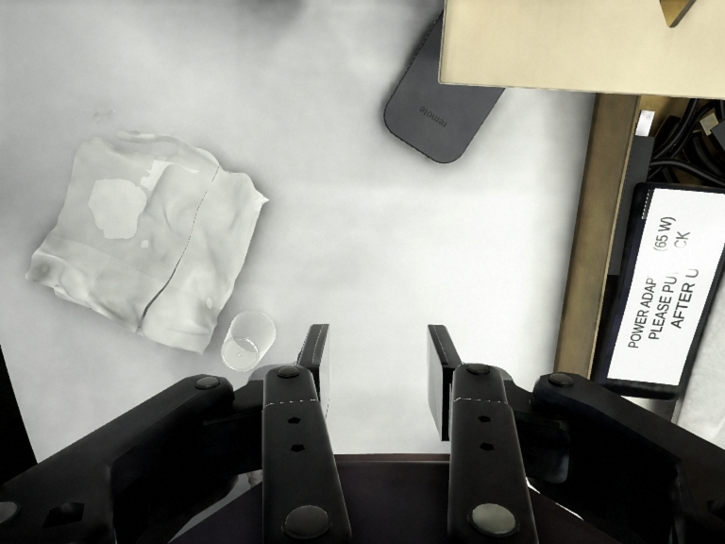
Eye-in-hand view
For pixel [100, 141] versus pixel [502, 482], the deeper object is pixel [100, 141].
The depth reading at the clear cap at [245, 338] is 11 inches.
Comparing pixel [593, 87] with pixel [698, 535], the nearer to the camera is pixel [698, 535].
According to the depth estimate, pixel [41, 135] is 11 inches from the camera.
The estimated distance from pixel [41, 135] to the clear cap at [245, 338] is 6 inches.
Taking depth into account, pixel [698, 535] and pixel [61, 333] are 13 inches apart.
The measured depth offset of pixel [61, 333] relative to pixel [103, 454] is 9 inches.
